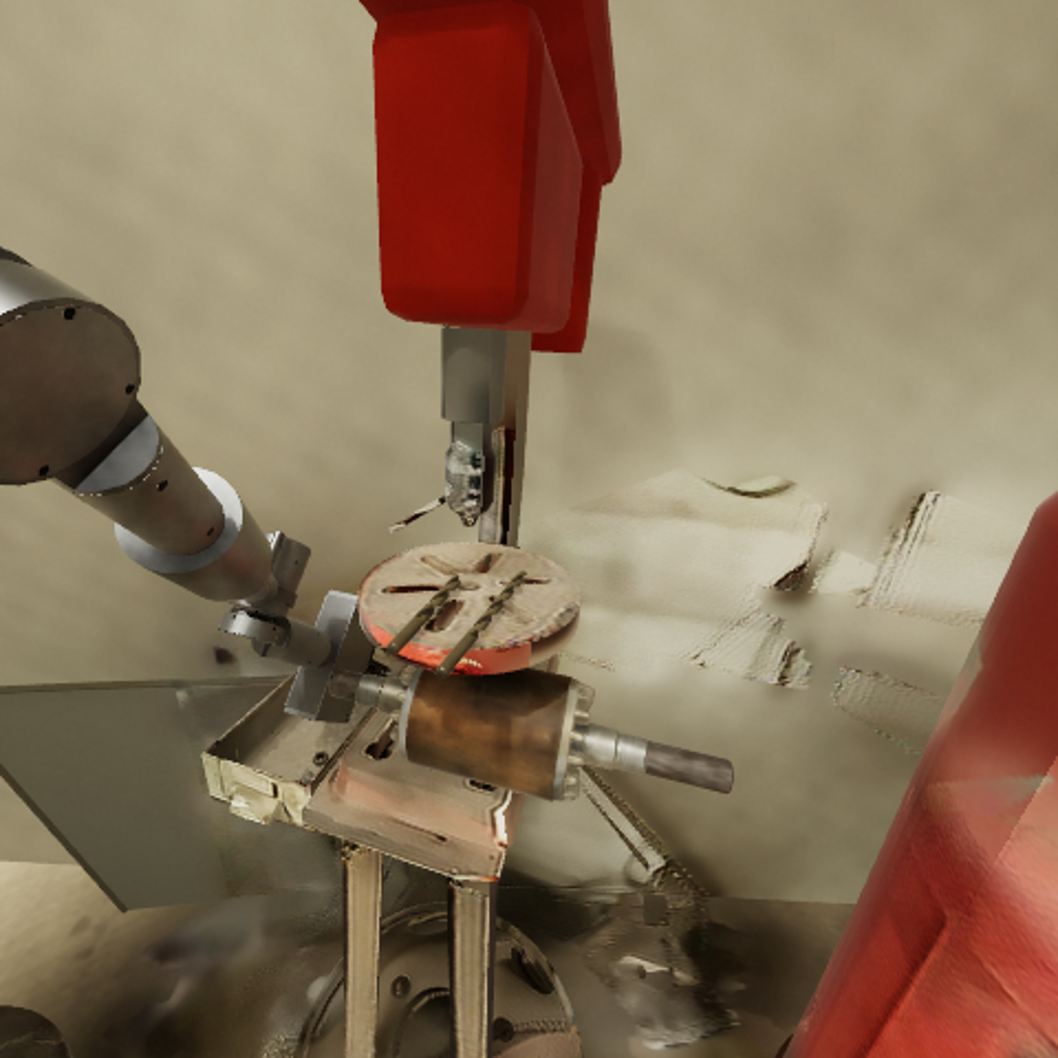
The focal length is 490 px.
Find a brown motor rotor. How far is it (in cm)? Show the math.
Location: (523, 730)
Opposite edges: (331, 676), (731, 785)
Size in pixels = sqrt((731 - 331)**2 + (785 - 676)**2) = 415 px
Real size ~ 37.2 cm
Distance = focal length * real size / size in pixels = 490 * 37.2 / 415 = 43.9 cm
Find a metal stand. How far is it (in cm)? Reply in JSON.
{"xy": [358, 840], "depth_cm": 44.1}
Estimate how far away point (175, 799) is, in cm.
113.7
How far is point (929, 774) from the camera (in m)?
0.414
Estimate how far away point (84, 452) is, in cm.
16.1
